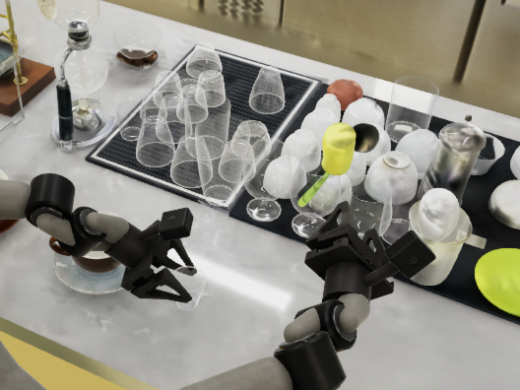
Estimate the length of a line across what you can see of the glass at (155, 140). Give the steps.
Actual size ≈ 9.6 cm
Edges: (155, 115), (155, 167)
Size in the image = 167 - 115 = 52 px
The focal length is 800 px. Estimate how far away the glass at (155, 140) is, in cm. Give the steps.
Depth = focal length × actual size / size in the image = 800 × 9.6 / 52 = 147.7 cm
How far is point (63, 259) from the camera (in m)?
1.302
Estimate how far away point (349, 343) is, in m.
0.887
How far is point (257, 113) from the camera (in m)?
1.601
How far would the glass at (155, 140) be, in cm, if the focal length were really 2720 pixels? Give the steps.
Depth = focal length × actual size / size in the image = 2720 × 9.6 / 52 = 502.2 cm
